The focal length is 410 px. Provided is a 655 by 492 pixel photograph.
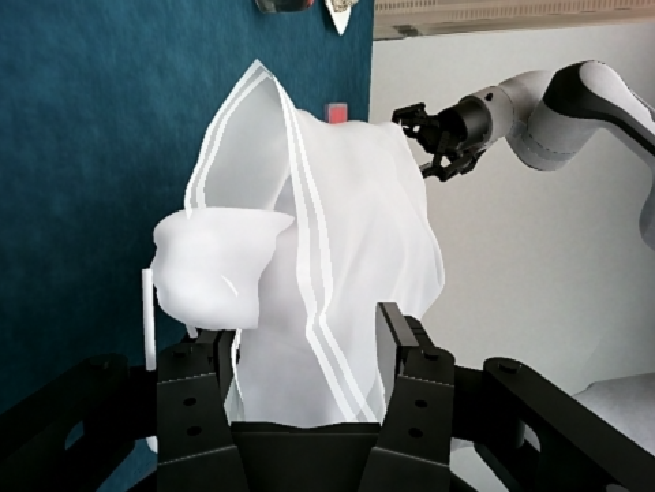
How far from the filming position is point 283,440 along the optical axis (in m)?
0.079

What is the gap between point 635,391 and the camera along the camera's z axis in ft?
1.957

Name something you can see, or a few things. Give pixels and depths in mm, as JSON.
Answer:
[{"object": "white bag", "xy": [373, 235], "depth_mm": 171}]

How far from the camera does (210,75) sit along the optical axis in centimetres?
34.2

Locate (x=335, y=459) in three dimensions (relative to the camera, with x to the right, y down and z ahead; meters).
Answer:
(0.001, 0.039, 0.075)

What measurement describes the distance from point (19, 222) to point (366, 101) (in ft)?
3.020

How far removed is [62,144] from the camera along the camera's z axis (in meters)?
0.212

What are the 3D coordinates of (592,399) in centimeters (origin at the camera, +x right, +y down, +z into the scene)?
(38.0, 22.0, 60.3)

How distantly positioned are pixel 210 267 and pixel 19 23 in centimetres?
16.7

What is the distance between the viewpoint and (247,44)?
0.400 metres

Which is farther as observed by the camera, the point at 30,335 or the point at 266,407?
the point at 30,335

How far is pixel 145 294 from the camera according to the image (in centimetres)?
10.6

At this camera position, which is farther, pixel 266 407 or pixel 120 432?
pixel 266 407

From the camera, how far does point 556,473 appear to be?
3.31 inches

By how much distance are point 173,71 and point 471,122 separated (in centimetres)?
50.1

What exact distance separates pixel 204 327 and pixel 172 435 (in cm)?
5.0

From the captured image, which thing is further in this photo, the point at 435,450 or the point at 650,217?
the point at 650,217

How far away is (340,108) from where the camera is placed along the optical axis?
0.731 meters
